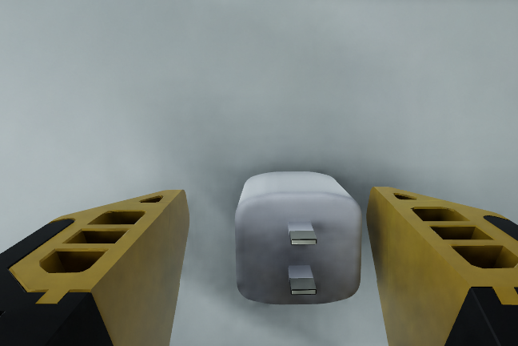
Counting only the direction the gripper points, the surface at (342,77) is ahead of the jaw tips by 4 cm.
The arm's lateral step to align the jaws with the surface at (492,122) is 8 cm to the right.
Looking down the gripper's axis, the fingertips are behind the surface at (492,122) by 3 cm.
The side-to-side move that centers the gripper on the surface at (342,77) is 2 cm to the right.
